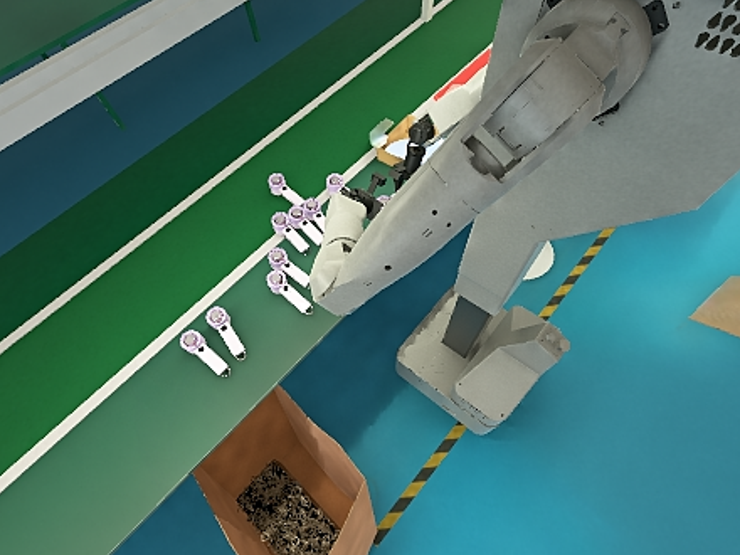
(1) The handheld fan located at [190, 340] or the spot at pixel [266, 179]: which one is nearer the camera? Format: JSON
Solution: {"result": "handheld fan located at [190, 340]"}
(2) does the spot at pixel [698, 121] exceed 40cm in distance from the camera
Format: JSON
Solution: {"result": true}
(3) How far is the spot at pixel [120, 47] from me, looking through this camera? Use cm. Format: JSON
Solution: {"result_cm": 52}
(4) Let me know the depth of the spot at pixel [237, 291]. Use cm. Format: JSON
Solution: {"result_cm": 127}
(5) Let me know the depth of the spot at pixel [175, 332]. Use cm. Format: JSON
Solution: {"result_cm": 119}
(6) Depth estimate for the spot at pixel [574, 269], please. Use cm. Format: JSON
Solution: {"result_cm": 213}
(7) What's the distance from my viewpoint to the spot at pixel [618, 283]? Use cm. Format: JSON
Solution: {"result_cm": 207}
